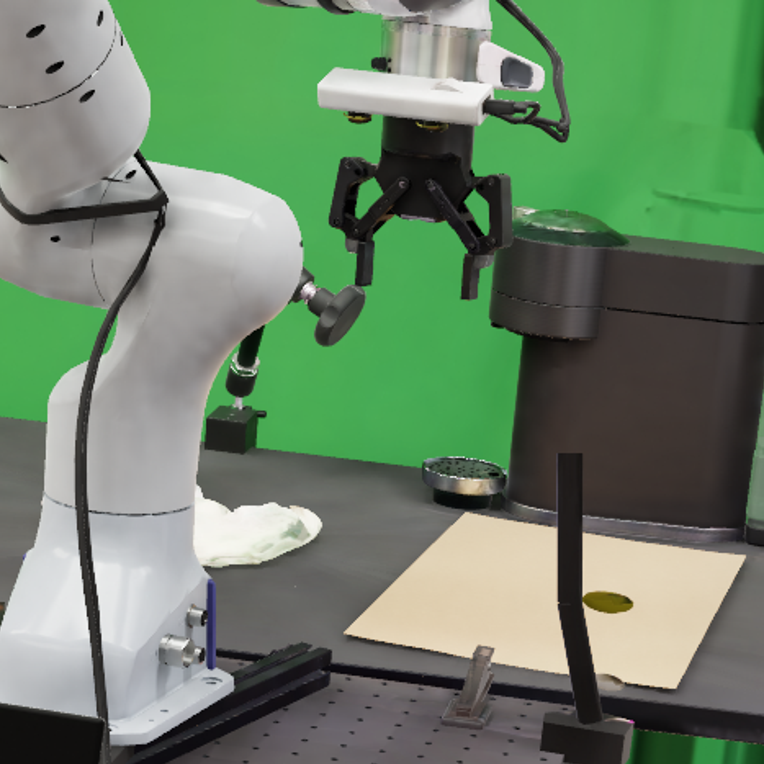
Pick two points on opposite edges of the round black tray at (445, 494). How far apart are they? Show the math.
Real size ≈ 8.4 cm
Edges: (425, 483), (505, 483)
Apparent size = 505 - 425 = 80 px
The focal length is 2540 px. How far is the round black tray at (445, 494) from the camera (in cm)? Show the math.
Depth = focal length × real size / apparent size = 2540 × 8.4 / 80 = 266.7 cm
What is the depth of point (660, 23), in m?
2.754
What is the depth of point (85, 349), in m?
2.886
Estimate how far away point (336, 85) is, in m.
1.969
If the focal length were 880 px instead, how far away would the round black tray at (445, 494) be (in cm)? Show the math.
Depth = focal length × real size / apparent size = 880 × 8.4 / 80 = 92.4 cm
